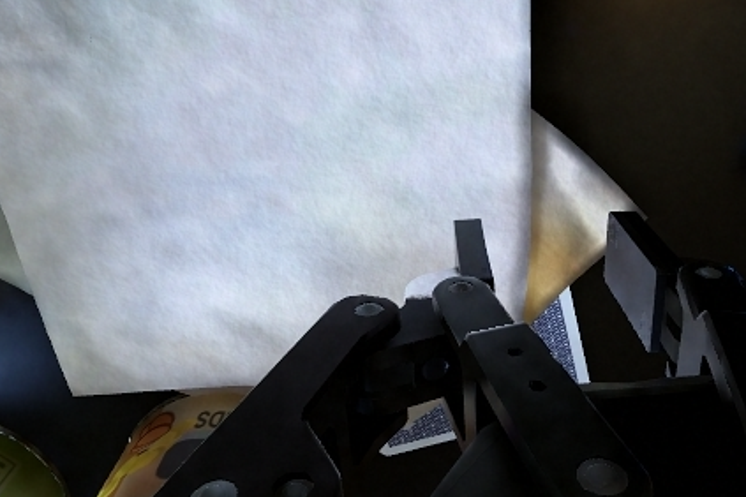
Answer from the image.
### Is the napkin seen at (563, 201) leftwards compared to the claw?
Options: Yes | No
No

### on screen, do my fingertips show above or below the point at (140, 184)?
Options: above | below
below

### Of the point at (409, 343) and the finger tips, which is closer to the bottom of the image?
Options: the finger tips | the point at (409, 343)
the point at (409, 343)

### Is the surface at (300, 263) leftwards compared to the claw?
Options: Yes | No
Yes

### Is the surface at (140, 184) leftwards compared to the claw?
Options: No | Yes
Yes

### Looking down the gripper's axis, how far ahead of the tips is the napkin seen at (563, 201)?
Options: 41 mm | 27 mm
41 mm

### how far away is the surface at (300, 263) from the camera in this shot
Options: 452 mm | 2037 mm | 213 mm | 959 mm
213 mm

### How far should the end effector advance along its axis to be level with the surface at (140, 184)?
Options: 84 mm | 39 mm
39 mm

